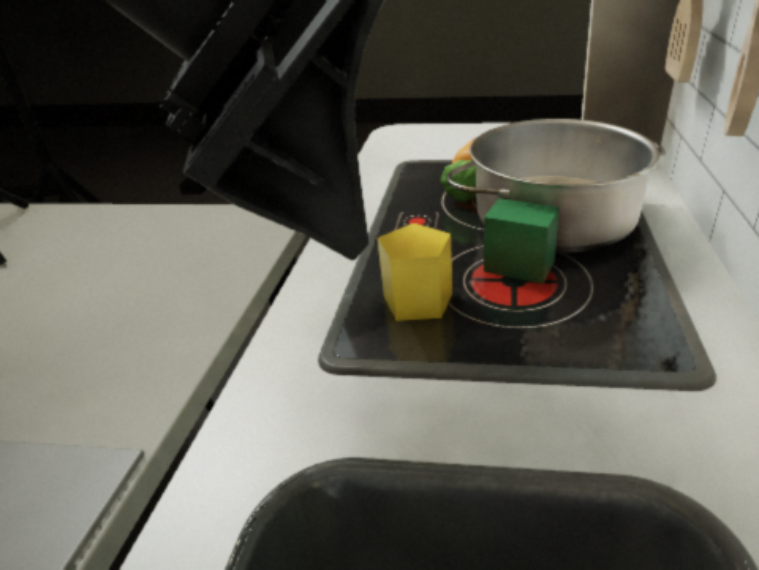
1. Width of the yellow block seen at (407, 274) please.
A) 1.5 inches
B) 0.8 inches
A
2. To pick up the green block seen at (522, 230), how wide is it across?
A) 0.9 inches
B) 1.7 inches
B
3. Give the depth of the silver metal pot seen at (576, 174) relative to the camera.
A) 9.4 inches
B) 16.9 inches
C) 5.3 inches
B
